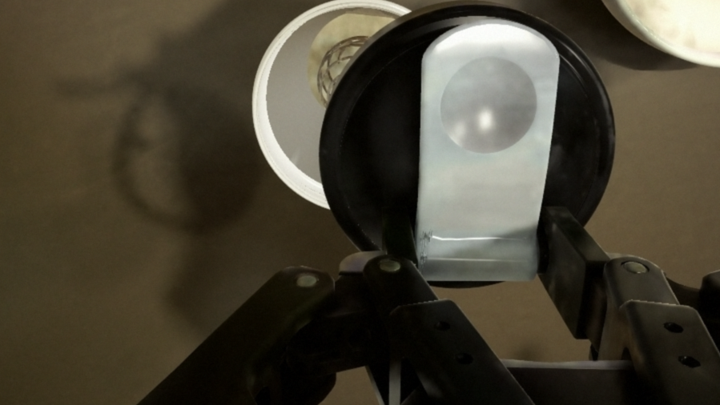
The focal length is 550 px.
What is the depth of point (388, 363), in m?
0.125
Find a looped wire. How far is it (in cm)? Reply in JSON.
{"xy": [355, 38], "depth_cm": 30.7}
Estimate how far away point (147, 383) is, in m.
0.447
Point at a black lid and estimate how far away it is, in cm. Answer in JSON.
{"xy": [470, 131], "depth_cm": 14.4}
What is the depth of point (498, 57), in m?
0.137
